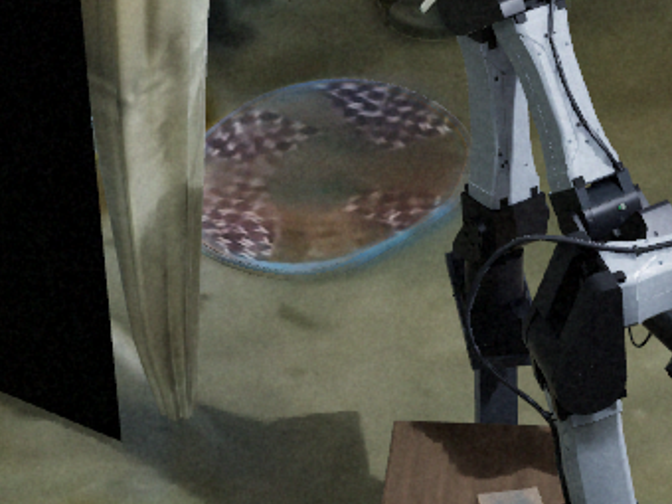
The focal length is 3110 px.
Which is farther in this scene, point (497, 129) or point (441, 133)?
point (441, 133)

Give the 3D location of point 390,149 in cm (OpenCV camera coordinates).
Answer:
(7.5, -14.1, 427.6)

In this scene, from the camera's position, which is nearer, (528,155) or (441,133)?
(528,155)

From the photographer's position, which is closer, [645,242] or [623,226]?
[645,242]

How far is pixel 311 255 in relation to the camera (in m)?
4.054

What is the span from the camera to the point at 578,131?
307.4cm

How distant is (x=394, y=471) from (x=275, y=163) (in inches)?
42.22

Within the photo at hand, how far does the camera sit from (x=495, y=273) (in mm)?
3297

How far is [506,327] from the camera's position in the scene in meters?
3.298

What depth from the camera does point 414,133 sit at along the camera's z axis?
169.67 inches

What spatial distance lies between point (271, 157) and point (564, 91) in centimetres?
124.2

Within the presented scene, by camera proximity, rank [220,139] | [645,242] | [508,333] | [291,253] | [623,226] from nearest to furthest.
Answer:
[645,242], [623,226], [508,333], [291,253], [220,139]

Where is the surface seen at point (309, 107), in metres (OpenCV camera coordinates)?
(-0.038, -0.203, 4.384)

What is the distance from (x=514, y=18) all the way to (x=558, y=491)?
19.92 inches

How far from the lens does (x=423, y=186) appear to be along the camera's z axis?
418.7cm

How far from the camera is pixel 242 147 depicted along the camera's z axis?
14.116 ft

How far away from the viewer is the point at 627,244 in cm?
260.1

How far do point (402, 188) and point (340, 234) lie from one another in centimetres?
13.8

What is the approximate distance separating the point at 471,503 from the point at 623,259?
68.3 centimetres

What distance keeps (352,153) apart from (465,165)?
0.160m

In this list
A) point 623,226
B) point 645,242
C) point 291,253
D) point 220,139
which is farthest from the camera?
point 220,139

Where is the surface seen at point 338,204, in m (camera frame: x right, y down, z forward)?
(0.004, -0.063, 4.158)

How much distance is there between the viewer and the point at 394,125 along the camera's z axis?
4330 millimetres
